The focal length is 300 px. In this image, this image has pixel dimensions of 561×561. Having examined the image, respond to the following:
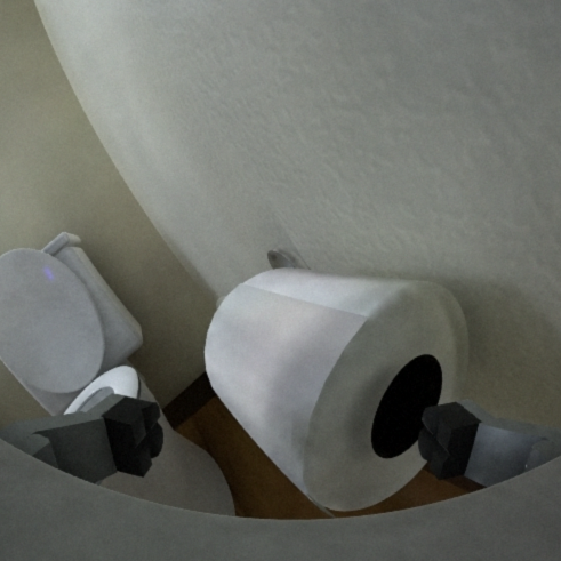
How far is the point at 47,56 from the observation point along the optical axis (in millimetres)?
672

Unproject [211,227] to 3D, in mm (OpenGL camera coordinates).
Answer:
(-95, 71, -405)

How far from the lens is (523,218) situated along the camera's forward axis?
0.276 ft

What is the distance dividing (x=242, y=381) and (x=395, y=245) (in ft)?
0.339

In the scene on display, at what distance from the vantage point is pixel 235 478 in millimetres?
713

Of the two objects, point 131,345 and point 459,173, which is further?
point 131,345

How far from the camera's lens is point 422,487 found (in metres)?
0.441

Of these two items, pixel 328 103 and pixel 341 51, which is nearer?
pixel 341 51

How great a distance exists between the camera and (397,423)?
5.08 inches

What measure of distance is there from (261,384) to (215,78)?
0.184 metres

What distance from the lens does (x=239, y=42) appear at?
0.127 m

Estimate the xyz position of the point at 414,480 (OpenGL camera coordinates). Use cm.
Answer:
(24.9, -40.0, -46.3)

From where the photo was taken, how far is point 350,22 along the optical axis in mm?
80

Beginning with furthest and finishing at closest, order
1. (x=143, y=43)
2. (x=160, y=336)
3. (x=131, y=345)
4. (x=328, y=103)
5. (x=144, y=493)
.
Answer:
(x=160, y=336) → (x=131, y=345) → (x=144, y=493) → (x=143, y=43) → (x=328, y=103)

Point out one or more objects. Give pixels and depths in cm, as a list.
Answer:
- toilet roll (334, 355): 8.7 cm

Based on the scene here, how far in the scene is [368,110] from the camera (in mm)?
106

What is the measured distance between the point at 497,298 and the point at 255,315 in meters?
0.116

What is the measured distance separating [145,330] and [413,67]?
1.089 m
